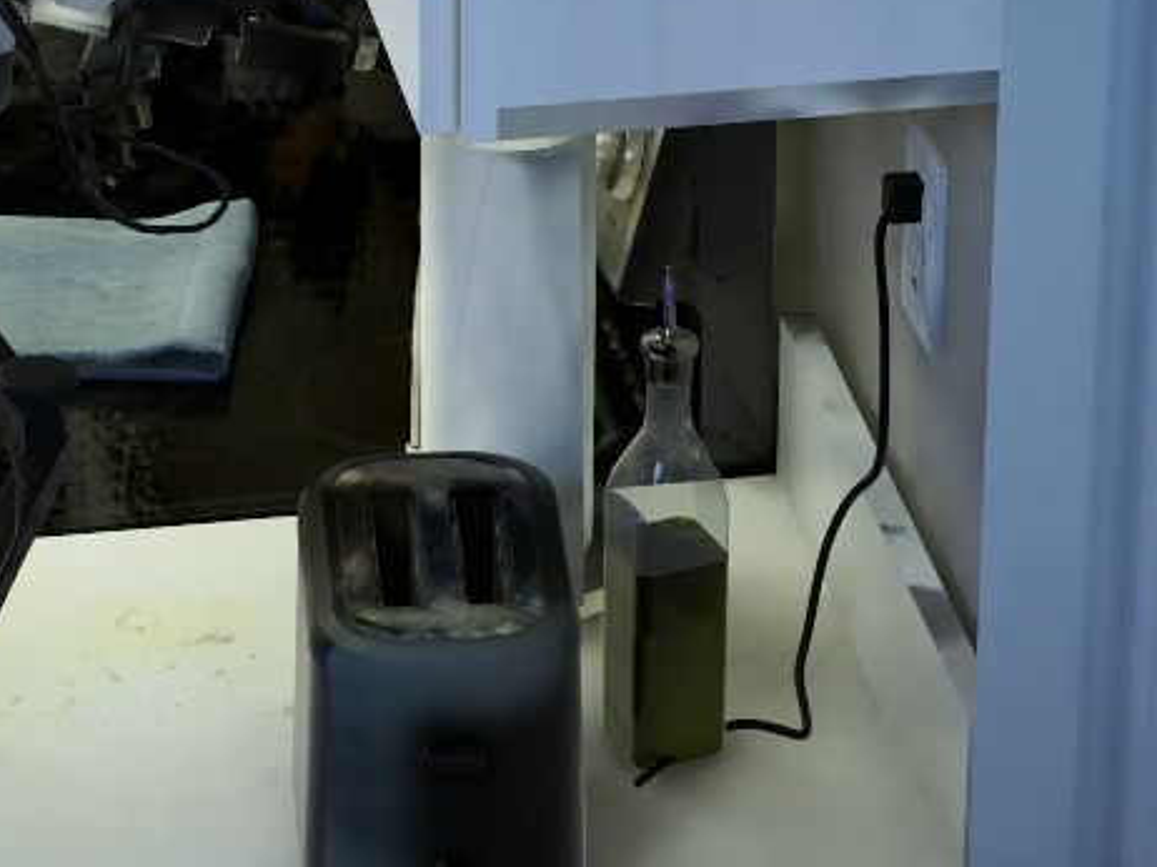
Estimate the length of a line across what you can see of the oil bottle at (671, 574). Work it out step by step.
Real span: about 7.2 cm
Endpoints: (603, 574), (728, 575)
Apparent span = sqrt((728 - 603)^2 + (575 - 574)^2) = 125 px
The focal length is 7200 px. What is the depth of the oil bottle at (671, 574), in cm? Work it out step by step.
Distance = focal length * real span / apparent span = 7200 * 7.2 / 125 = 414.7 cm
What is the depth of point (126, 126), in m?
4.113
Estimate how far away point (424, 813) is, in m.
3.852
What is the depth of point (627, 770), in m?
4.073
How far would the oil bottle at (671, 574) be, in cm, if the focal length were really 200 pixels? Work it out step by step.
Distance = focal length * real span / apparent span = 200 * 7.2 / 125 = 11.5 cm
